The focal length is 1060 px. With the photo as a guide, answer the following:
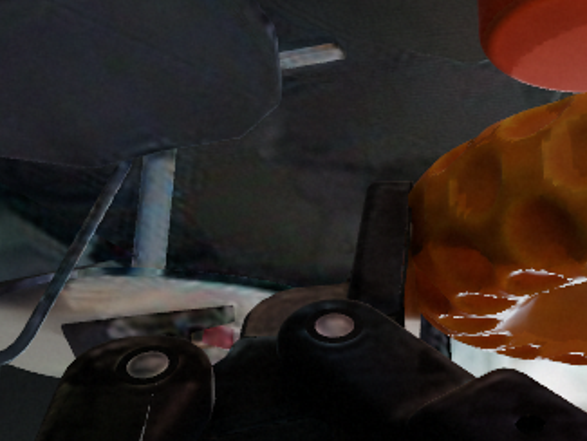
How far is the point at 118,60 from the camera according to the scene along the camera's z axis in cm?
130.9

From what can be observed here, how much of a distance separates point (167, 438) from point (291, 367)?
1.5 centimetres

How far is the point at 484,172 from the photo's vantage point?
0.129m

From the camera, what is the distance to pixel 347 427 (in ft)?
0.341

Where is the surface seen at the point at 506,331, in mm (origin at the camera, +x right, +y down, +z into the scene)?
(32, 17, 158)

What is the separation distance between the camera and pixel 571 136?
12.0 cm

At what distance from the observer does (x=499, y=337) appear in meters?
0.163

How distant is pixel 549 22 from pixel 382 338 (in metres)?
0.065

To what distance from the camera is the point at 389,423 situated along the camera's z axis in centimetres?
9.8

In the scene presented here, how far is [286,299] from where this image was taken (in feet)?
0.427

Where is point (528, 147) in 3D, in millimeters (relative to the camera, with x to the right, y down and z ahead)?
(28, -8, 122)

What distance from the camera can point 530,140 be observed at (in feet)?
0.400

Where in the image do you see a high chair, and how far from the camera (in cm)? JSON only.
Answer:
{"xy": [103, 71], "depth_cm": 133.8}
